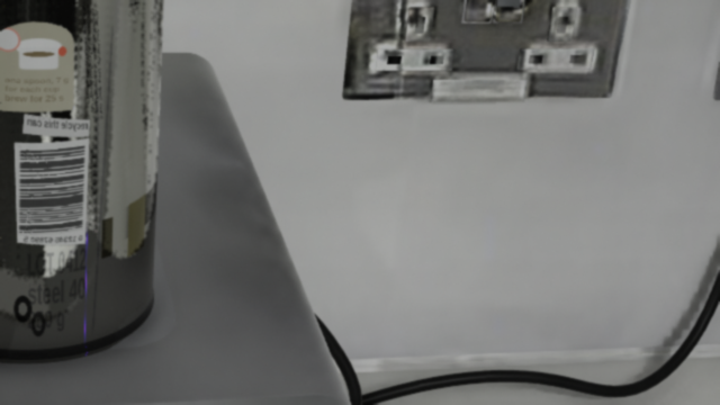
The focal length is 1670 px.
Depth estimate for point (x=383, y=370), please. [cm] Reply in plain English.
The depth at point (x=383, y=370) is 93.8 centimetres.
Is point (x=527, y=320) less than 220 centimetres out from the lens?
yes
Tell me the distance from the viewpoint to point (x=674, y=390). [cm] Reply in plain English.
In this image, the depth of point (x=674, y=390) is roughly 94.5 centimetres.
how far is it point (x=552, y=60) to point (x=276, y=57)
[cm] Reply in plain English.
The straight-line distance between point (x=552, y=60) and point (x=276, y=57) is 14.6 centimetres.
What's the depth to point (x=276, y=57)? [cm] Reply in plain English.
Looking through the camera, point (x=276, y=57) is about 84.2 centimetres away.
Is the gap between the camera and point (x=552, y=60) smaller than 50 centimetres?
no
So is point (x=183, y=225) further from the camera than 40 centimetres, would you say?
yes
